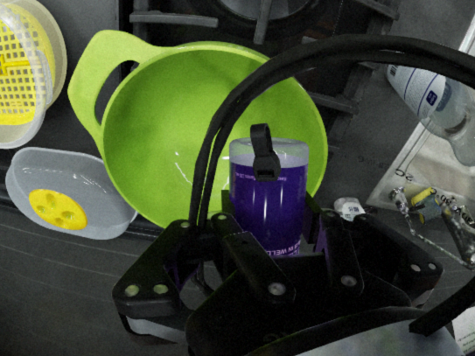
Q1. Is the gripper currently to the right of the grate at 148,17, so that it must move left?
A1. Yes

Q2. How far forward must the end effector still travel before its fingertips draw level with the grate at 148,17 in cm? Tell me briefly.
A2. Estimated 7.4 centimeters.

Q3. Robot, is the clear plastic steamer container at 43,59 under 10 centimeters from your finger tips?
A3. No

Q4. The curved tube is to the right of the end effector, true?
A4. Yes

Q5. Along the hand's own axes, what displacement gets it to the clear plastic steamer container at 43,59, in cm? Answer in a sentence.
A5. The fingertips will meet the clear plastic steamer container at 43,59 after a gripper-frame move of 17.8 centimeters to the left, 11.5 centimeters up and 3.6 centimeters forward.

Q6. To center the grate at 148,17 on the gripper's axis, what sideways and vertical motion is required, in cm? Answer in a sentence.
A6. The gripper should go 9.2 centimeters to the left and 14.6 centimeters up.

